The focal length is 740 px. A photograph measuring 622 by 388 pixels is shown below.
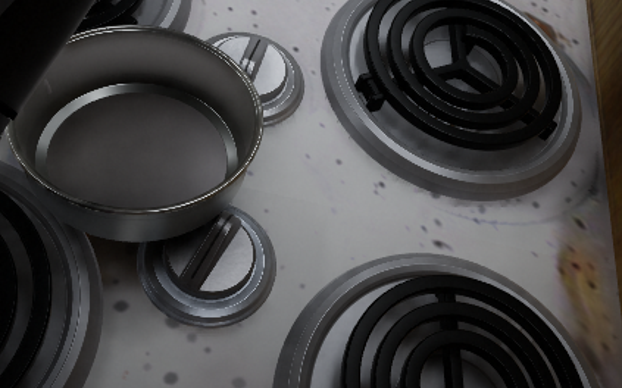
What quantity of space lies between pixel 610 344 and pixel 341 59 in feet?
0.587

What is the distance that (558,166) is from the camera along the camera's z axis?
364 mm

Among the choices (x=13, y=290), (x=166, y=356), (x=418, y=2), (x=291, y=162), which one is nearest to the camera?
(x=13, y=290)

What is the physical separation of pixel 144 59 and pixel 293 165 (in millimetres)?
81

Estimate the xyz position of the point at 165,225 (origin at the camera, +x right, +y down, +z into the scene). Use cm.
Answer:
(-5.4, 1.2, 27.5)

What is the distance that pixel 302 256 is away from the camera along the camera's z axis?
12.42 inches

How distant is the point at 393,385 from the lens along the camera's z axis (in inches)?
11.41

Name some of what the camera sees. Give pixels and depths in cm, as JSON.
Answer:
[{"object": "saucepan", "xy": [146, 122], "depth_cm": 32.1}, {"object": "hob knob", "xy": [199, 257], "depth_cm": 28.6}]

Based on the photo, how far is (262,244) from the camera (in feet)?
1.008

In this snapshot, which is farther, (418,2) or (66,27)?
(418,2)

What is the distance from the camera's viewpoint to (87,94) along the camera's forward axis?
0.324 metres

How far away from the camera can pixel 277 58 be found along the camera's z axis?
0.352 meters

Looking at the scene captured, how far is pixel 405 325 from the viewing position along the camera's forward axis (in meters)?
0.288

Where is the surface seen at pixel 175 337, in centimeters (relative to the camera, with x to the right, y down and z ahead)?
(-5.2, 5.5, 28.5)

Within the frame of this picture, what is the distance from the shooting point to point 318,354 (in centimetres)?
28.8

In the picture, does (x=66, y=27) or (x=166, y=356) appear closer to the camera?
(x=66, y=27)

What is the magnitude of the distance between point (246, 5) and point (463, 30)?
0.111 meters

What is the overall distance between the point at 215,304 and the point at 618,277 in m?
0.189
